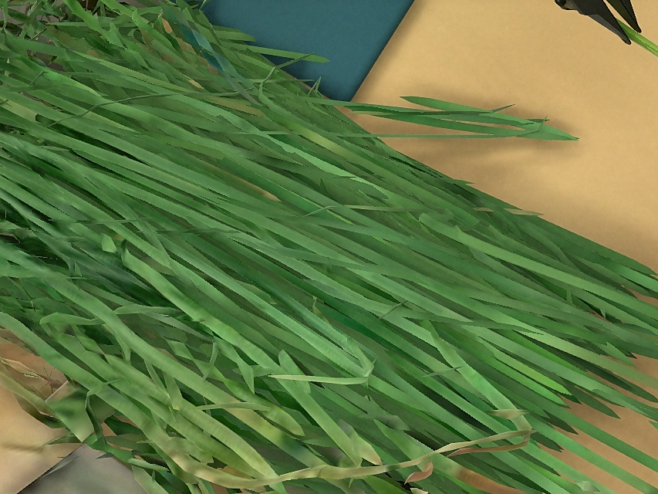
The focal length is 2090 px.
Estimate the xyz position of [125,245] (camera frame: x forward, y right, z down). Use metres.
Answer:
(1.016, -0.099, -0.001)

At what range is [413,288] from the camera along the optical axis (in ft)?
3.35

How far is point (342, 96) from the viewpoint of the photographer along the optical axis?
1093 mm

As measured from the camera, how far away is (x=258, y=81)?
1072 mm

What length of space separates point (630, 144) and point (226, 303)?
237 millimetres

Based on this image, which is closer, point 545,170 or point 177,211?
point 177,211

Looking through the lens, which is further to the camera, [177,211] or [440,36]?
[440,36]

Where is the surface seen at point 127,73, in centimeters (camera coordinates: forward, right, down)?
(106.1, -10.2, -8.8)

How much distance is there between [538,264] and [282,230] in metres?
0.12

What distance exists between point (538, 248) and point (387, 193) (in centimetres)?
8.0

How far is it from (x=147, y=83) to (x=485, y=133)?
0.18 metres

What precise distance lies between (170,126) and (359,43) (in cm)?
12.1

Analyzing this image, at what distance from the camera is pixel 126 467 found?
1.06 meters

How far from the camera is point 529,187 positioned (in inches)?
42.80

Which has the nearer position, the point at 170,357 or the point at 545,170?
the point at 170,357

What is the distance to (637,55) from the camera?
1102 millimetres

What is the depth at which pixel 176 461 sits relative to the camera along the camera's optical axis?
1015 mm

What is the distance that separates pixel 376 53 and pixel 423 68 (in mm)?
27

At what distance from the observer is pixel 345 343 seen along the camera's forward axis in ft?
3.28

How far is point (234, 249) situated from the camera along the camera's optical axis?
1016mm

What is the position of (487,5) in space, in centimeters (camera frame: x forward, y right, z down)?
(111.4, 8.4, -12.8)
